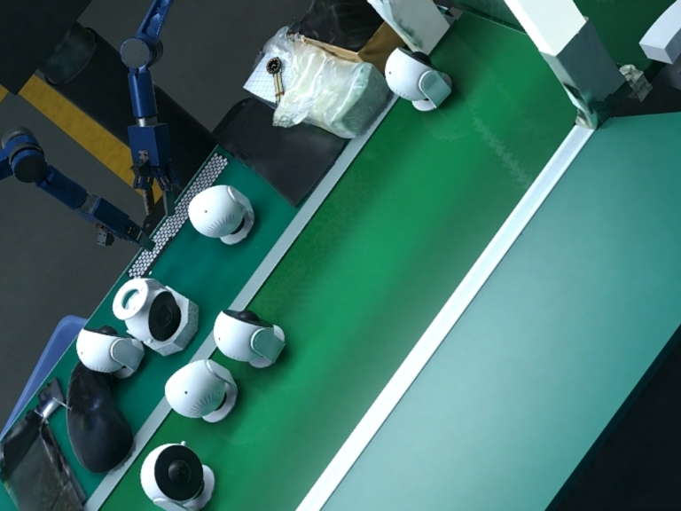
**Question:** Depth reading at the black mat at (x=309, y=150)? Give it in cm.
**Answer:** 233 cm.

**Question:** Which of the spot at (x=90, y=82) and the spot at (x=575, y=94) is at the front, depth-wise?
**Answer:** The spot at (x=575, y=94).

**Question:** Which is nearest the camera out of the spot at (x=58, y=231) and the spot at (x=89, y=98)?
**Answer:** The spot at (x=89, y=98).

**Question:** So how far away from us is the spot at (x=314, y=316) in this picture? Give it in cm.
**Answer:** 212 cm.

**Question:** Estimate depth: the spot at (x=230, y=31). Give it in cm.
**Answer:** 400 cm.

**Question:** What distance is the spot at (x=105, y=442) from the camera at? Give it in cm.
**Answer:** 218 cm.

